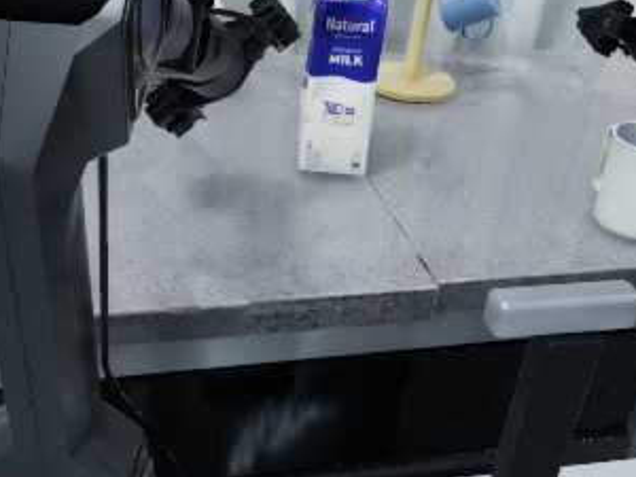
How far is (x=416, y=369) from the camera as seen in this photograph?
2.736ft

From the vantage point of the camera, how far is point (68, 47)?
12.58 inches

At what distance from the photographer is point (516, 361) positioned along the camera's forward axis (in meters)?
0.866

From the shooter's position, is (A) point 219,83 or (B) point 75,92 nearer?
(B) point 75,92

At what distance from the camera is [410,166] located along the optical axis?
96.6 cm

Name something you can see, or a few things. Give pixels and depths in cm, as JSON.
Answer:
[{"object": "wooden mug tree", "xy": [427, 81], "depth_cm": 117.3}]

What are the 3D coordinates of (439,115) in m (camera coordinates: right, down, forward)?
(0.161, -0.163, 1.108)

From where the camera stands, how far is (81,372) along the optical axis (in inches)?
16.13

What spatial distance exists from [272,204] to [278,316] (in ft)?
0.565

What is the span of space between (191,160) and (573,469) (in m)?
0.513

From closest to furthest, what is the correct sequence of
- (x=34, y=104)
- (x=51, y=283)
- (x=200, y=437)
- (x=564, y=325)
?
(x=34, y=104)
(x=51, y=283)
(x=564, y=325)
(x=200, y=437)

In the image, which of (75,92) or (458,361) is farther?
(458,361)

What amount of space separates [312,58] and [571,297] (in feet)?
1.547

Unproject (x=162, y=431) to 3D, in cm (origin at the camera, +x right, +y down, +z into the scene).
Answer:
(-15.2, 18.8, 78.6)

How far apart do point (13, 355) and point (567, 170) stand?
759mm

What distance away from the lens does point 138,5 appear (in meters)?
0.331

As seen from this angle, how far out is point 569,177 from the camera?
973mm

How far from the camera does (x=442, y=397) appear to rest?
865mm
